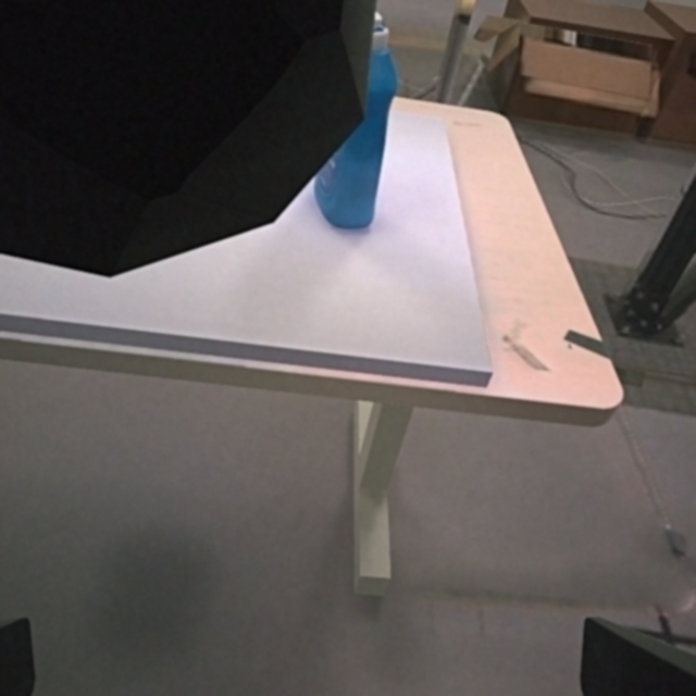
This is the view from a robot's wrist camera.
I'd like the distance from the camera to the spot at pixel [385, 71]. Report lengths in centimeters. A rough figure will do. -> I'd say 57 cm.
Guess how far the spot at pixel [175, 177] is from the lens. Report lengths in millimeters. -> The camera is 24 mm from the spot at pixel [175, 177].
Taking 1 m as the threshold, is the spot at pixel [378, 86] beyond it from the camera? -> No.
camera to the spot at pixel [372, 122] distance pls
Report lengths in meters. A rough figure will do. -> It's 0.59 m away.
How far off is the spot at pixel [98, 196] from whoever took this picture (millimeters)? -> Estimated at 17 mm.
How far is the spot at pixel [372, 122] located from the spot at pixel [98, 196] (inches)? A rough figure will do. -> About 24 in, straight-line.
